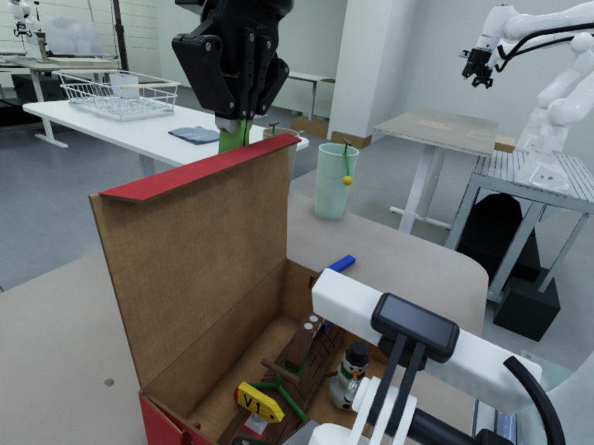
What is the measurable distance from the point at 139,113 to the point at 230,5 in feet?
4.69

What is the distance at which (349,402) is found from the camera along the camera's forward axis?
350mm

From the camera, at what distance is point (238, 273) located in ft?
1.11

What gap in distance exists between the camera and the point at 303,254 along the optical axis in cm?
62.2

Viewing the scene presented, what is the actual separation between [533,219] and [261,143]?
5.859 ft

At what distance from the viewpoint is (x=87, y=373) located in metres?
0.37

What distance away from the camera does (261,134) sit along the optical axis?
138.6 cm

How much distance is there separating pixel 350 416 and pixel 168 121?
1.38 meters

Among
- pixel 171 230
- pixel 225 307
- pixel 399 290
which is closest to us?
pixel 171 230

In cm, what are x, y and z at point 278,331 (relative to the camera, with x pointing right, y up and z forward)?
(-2.6, -14.8, 44.9)

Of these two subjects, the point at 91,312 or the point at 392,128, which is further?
the point at 392,128

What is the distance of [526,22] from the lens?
4.456 ft

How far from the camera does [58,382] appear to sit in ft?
1.17

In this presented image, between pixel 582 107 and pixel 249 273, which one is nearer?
pixel 249 273

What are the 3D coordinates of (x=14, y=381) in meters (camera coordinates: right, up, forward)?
(-0.304, -0.171, 0.353)

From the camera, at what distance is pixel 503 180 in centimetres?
165.3

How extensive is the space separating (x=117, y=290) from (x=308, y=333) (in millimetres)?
194
